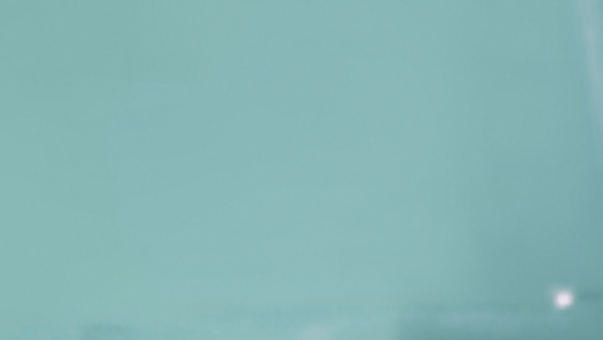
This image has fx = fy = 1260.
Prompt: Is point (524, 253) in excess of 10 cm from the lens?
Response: Yes.

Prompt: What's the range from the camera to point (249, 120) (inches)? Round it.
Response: It's about 12 in away.

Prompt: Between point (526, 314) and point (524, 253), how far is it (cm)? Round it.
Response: Around 2 cm.

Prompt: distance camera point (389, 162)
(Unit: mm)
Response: Around 303 mm.

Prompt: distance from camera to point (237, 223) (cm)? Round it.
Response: Roughly 33 cm.

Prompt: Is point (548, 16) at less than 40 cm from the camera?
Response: Yes.

